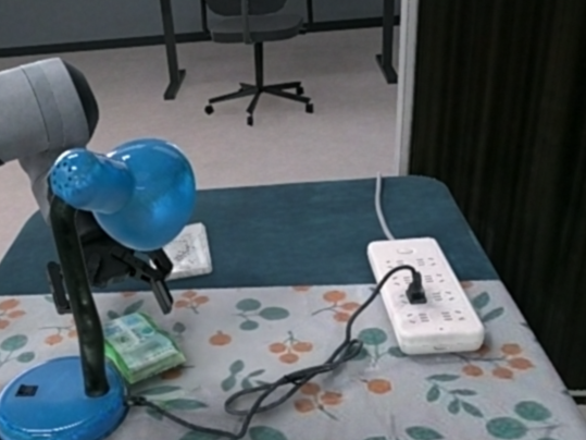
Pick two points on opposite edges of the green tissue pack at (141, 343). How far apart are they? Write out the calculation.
Real size ≈ 7.1 cm
Endpoints: (108, 357), (165, 334)
Apparent size = √((165 − 108)² + (357 − 334)²) = 61 px
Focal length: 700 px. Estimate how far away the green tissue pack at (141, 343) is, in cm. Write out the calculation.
Distance = focal length × real size ÷ apparent size = 700 × 7.1 ÷ 61 = 81.5 cm
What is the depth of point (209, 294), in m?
0.935
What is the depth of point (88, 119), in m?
0.797
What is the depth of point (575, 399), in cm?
153.8
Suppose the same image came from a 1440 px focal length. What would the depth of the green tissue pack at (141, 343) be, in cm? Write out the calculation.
Distance = focal length × real size ÷ apparent size = 1440 × 7.1 ÷ 61 = 167.6 cm
